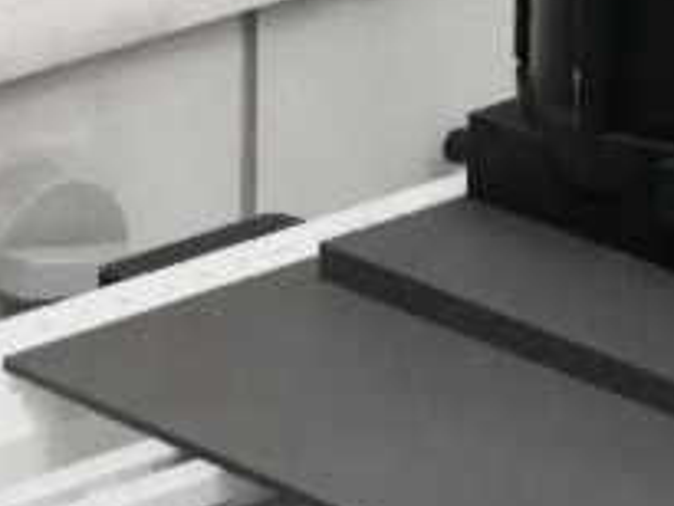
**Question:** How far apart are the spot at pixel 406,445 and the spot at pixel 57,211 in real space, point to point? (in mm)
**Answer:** 234 mm

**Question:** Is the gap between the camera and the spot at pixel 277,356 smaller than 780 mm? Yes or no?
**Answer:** no

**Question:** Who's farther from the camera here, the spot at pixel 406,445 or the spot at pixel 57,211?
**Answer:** the spot at pixel 57,211

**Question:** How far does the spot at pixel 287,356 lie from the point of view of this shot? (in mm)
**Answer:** 1168 mm

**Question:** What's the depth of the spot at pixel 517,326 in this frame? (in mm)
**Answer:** 1168 mm

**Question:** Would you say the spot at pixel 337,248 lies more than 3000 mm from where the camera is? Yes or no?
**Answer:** no

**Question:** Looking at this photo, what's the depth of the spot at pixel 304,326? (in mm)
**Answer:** 1182 mm

